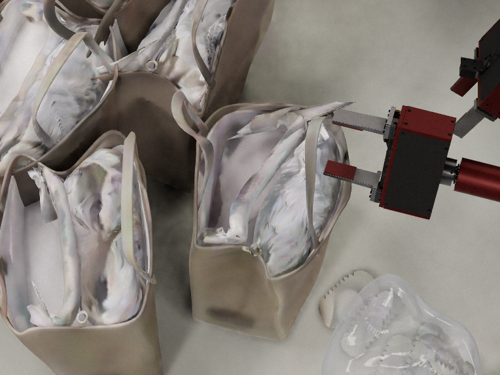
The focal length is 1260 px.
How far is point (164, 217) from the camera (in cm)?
211.7
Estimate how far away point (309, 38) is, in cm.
226.8
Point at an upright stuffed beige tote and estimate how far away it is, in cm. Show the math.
Pixel: (260, 162)
Opposite edges: (248, 335), (264, 102)
Apparent span = sqrt((264 - 248)**2 + (335 - 102)**2) = 234 px
Real span ~ 37.5 cm
Depth = focal length * real span / apparent span = 1260 * 37.5 / 234 = 201.9 cm
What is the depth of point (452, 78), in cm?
225.5
